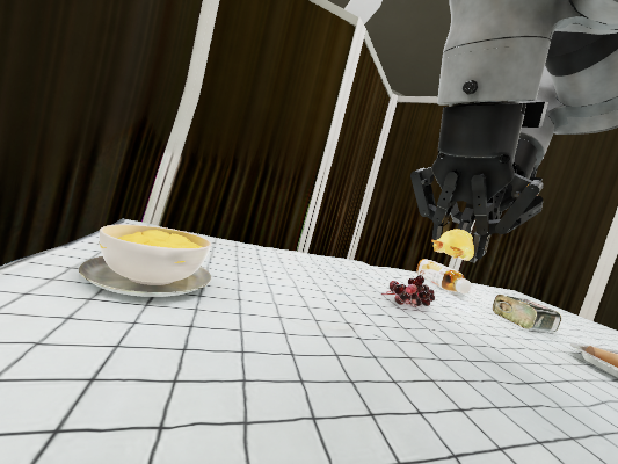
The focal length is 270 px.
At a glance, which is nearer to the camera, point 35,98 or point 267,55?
point 35,98

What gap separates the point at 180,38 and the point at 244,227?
0.557m

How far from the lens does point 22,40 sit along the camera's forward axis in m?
0.534

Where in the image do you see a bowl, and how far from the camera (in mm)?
[138,267], 301 mm

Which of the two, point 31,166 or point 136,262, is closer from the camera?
point 136,262

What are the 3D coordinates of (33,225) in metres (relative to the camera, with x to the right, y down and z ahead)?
(-0.595, -0.014, 0.640)

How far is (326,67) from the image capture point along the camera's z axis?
2.932ft

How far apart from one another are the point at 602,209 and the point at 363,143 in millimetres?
986

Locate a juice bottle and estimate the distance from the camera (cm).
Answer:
(436,273), 75.4 cm

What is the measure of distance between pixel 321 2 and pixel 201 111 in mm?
519

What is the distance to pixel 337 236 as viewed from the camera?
125.1 cm

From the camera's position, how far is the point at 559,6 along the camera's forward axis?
0.199 metres

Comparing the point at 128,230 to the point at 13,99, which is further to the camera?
the point at 13,99

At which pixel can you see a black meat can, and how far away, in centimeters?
(523, 313), 54.0 centimeters

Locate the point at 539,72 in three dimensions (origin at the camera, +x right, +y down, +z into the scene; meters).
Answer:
(0.201, -0.138, 0.217)

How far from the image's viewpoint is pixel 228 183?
35.91 inches

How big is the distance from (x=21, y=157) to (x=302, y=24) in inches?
31.21

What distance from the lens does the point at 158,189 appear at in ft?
2.917

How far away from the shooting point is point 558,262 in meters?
1.025

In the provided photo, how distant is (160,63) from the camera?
73.1cm

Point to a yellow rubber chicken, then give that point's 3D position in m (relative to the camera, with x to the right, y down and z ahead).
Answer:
[453, 238], at (0.168, 0.007, 0.297)
